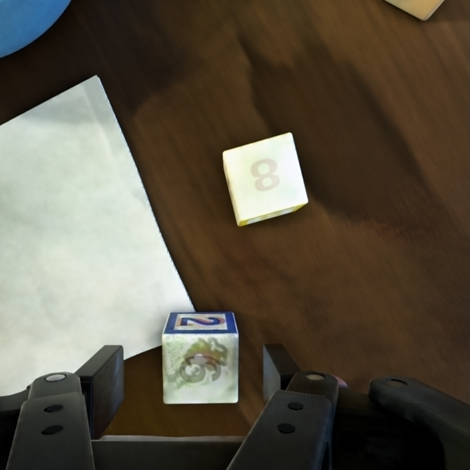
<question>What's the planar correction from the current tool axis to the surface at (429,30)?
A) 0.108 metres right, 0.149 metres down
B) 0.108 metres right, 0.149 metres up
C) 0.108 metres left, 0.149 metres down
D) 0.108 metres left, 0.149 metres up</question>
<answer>B</answer>
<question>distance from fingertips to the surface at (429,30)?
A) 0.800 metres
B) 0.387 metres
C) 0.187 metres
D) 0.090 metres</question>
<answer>C</answer>
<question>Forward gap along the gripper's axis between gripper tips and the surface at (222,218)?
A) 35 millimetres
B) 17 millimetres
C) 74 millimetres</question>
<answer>A</answer>
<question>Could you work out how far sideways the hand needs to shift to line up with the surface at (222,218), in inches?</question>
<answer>0.4 inches right</answer>
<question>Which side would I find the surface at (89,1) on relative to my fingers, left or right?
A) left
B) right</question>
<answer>A</answer>
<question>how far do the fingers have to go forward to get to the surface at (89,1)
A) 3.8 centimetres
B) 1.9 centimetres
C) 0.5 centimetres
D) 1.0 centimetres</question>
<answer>A</answer>
